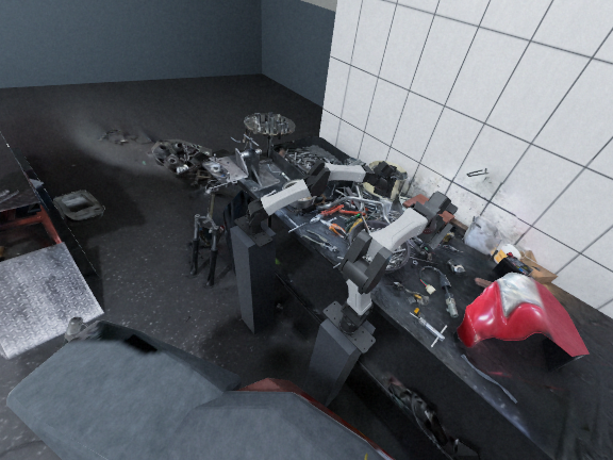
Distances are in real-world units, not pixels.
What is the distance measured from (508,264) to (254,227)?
1087 mm

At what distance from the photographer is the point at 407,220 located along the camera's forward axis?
662 millimetres

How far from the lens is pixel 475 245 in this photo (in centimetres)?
121.9

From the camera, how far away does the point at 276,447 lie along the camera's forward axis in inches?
26.58

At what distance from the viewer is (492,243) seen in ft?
3.836

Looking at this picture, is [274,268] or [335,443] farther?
[274,268]

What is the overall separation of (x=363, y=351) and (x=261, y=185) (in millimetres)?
959

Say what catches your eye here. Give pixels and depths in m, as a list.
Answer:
- red motorcycle fairing (511, 315): 0.792 m
- grey metal stand (250, 164): 1.432 m

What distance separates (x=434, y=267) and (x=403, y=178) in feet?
1.888

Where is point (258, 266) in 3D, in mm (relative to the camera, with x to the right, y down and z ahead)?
(-220, 169, 1279)

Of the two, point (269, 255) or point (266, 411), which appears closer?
point (266, 411)

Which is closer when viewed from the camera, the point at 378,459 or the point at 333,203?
the point at 378,459

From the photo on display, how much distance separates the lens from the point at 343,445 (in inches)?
27.22

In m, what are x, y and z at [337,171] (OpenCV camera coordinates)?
(0.131, -0.240, 1.101)

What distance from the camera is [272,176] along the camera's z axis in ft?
5.062

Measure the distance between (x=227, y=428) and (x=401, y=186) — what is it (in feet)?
4.104

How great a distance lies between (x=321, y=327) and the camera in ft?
3.044

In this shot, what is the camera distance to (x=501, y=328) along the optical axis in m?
0.804
